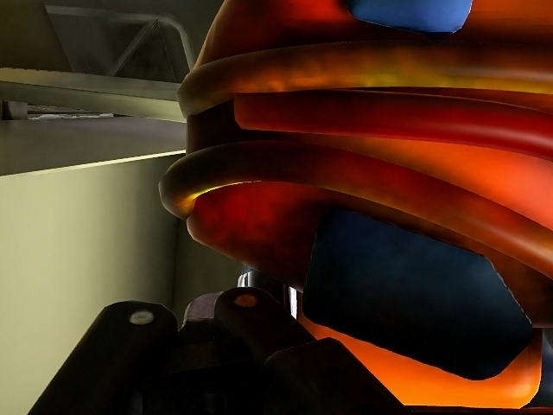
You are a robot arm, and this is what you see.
How much distance separates the camera from point x=371, y=164? Give it in cm. Round it. Digits only.
9
Range to point x=459, y=9? Give it in cm. Round it. Digits only.
9
Camera distance of point x=448, y=130? Give it in cm. Round it. Digits only.
9
how far away is point x=182, y=290 from the camera in this shot
Give it in cm. Round it. Digits only.
84
